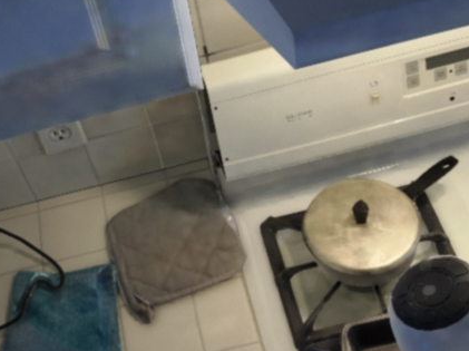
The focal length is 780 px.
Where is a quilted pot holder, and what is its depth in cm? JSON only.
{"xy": [177, 225], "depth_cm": 124.0}
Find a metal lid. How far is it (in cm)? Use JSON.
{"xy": [367, 207], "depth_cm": 107.1}
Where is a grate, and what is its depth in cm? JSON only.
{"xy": [281, 276], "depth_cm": 116.3}
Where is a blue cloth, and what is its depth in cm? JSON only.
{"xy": [79, 325], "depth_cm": 115.9}
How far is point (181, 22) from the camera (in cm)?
72.0
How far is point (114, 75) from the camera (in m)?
0.751
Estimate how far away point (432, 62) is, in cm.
110.9
